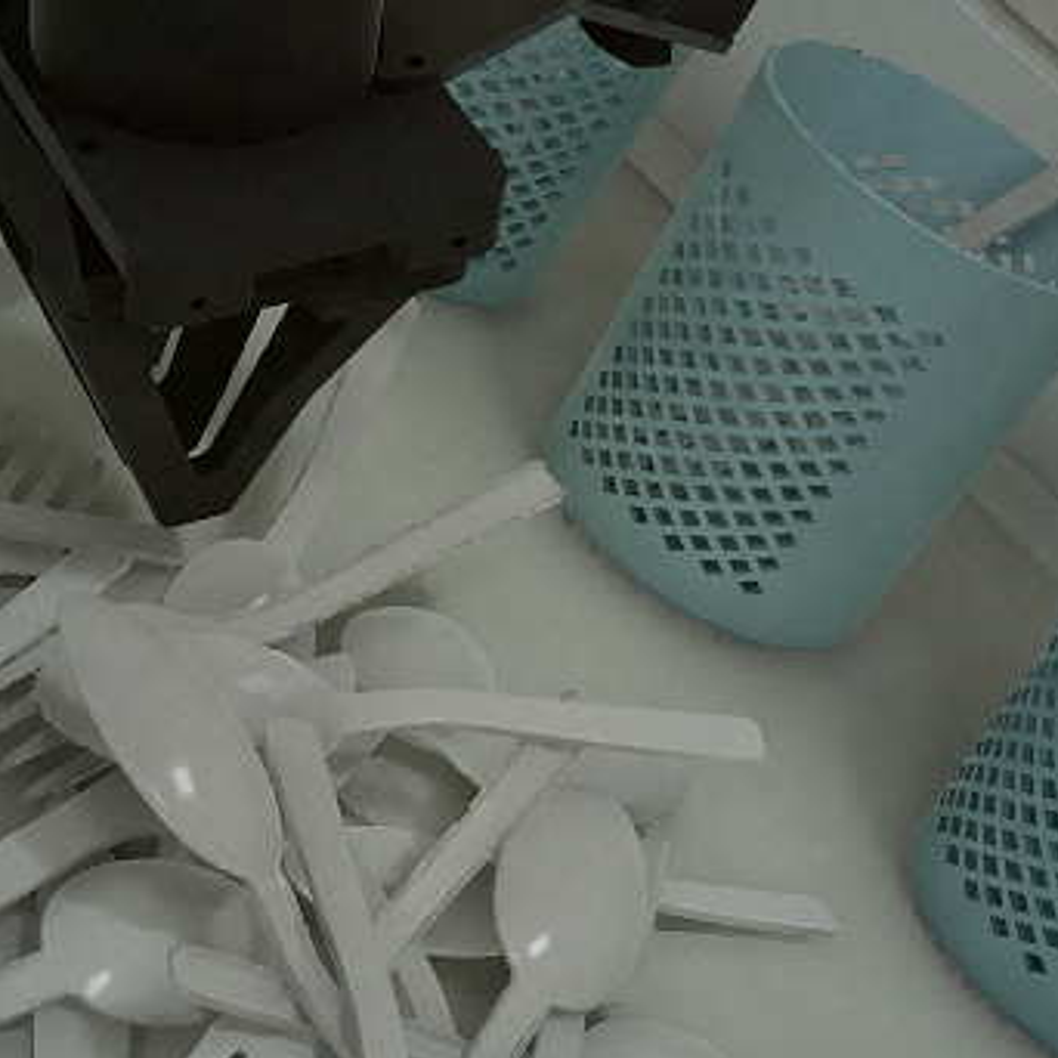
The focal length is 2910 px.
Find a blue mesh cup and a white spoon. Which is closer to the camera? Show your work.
Blue mesh cup: pixel (805, 527), depth ≈ 62.5 cm
White spoon: pixel (199, 805), depth ≈ 44.0 cm
Depths: 44.0 < 62.5
Closer: white spoon
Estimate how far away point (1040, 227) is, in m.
0.659
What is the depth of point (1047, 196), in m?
0.648
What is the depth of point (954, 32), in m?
0.776
